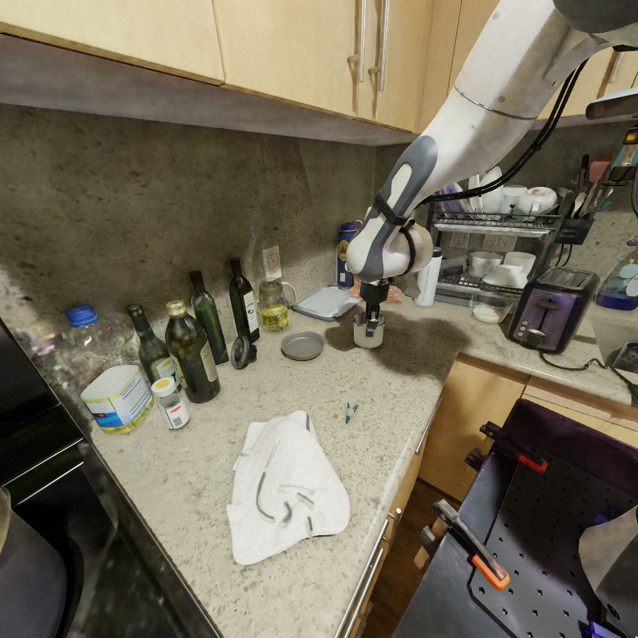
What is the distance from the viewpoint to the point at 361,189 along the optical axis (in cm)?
126.1

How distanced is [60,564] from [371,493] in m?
0.415

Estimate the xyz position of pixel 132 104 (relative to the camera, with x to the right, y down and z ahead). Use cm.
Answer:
(-30.3, -34.8, 42.3)

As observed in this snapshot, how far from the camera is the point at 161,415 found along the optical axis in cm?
60.0

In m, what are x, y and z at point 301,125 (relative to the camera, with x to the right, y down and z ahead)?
(-0.045, -0.493, 0.665)

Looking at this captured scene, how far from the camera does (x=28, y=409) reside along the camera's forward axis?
0.395 metres

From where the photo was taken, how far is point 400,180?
38.3 cm

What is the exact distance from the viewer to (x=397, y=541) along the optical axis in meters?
1.086

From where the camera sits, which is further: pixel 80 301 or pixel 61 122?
pixel 80 301

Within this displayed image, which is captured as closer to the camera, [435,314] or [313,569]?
[313,569]

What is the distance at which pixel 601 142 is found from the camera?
2.841 feet

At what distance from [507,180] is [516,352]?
0.583 m

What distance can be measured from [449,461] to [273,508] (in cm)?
91.6

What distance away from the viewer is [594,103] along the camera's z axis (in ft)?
1.564

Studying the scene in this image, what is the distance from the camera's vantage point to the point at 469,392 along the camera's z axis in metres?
0.867

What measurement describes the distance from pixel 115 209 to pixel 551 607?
92.4 cm

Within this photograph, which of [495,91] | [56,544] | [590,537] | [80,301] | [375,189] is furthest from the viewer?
[375,189]
